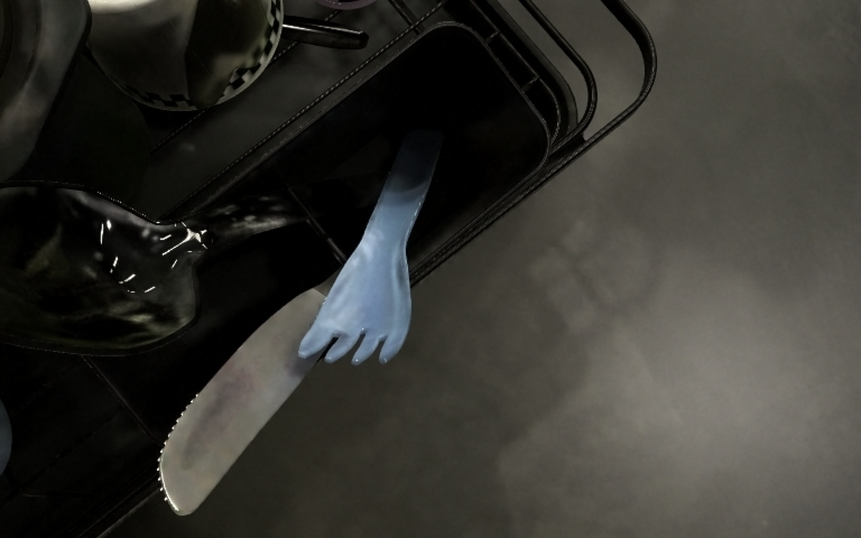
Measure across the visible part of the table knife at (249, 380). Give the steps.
Actual size ≈ 1.8 cm
Edges: (226, 362), (281, 406)
Size in pixels = sqrt((281 - 226)^2 + (406 - 362)^2) = 70 px
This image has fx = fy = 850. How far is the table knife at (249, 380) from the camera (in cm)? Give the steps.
Depth = focal length * actual size / size in pixels = 850 * 1.8 / 70 = 21.9 cm
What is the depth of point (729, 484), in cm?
39.6
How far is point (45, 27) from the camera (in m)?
0.24
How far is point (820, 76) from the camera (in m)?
0.42
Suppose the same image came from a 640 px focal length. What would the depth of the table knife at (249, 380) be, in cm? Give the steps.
Depth = focal length * actual size / size in pixels = 640 * 1.8 / 70 = 16.5 cm
